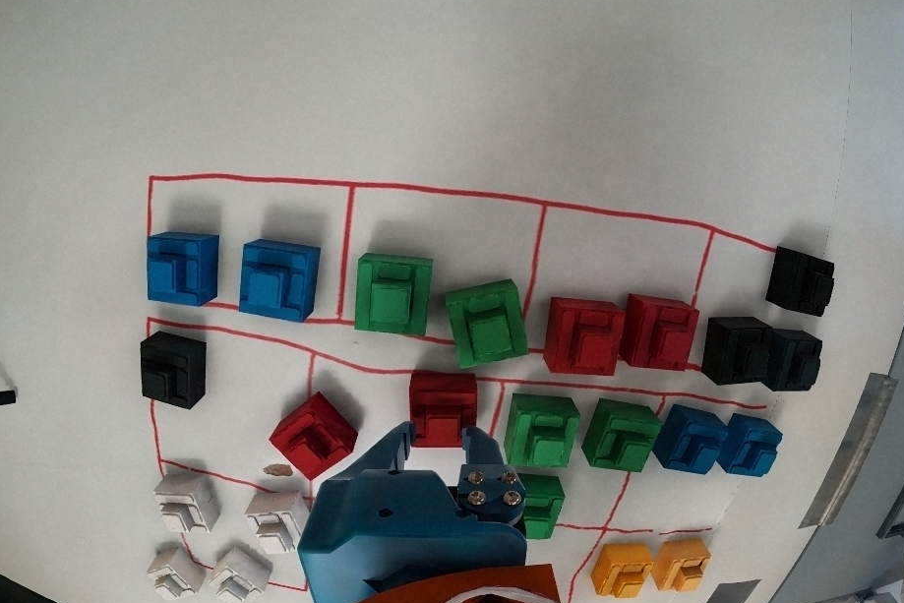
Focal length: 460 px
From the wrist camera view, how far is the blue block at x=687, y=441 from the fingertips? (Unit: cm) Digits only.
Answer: 13.2
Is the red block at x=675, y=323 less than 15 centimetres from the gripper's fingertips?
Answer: Yes.
